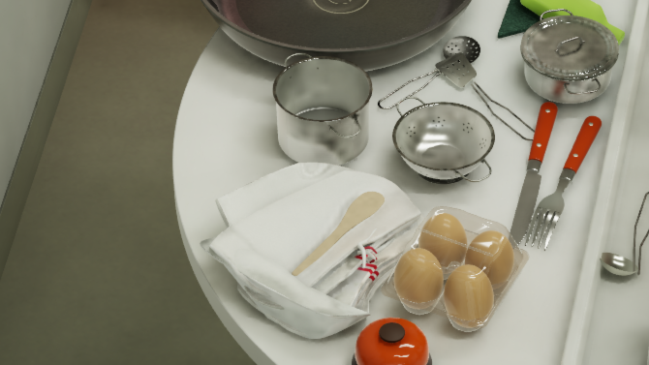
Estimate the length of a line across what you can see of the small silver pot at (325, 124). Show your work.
Real span ~ 9.0 cm
Opposite edges: (276, 105), (368, 113)
Apparent span = sqrt((368 - 276)**2 + (113 - 105)**2) = 92 px
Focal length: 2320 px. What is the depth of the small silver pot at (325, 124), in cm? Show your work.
Distance = focal length * real span / apparent span = 2320 * 9.0 / 92 = 227.0 cm
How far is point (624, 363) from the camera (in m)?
2.069
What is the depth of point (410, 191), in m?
2.249
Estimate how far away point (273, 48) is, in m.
2.340
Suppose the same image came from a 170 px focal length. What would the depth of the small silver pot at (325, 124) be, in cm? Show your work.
Distance = focal length * real span / apparent span = 170 * 9.0 / 92 = 16.6 cm
